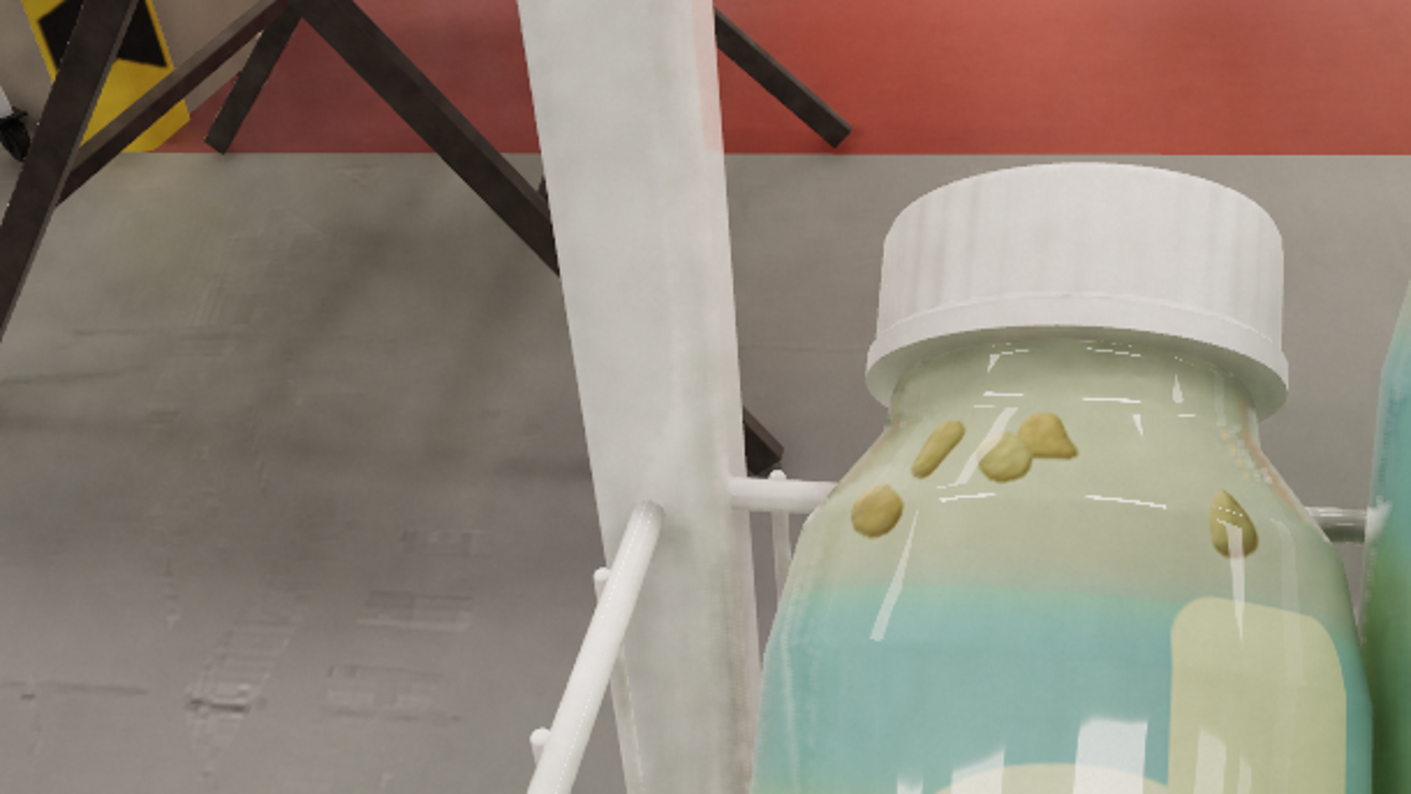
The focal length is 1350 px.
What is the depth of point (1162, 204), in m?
0.118
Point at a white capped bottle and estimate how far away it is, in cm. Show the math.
Pixel: (1000, 702)
Endpoints: (759, 695), (1371, 700)
Apparent size = sqrt((1371 - 759)^2 + (700 - 695)^2) = 612 px
Physical size: about 5.0 cm
Depth = focal length * physical size / apparent size = 1350 * 5.0 / 612 = 11.0 cm
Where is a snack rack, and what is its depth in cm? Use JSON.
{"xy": [618, 45], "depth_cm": 12.2}
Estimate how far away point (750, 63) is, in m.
1.302
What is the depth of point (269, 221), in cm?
131.6
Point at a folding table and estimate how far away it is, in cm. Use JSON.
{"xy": [100, 28], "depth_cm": 83.2}
